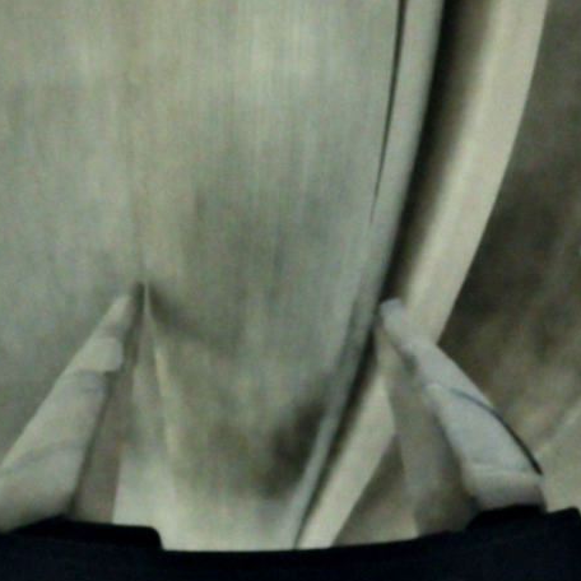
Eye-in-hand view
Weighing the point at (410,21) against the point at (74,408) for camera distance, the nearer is the point at (74,408).
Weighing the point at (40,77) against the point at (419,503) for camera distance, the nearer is the point at (419,503).
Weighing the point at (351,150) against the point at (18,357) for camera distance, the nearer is the point at (351,150).
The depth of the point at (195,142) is 8.3 cm.
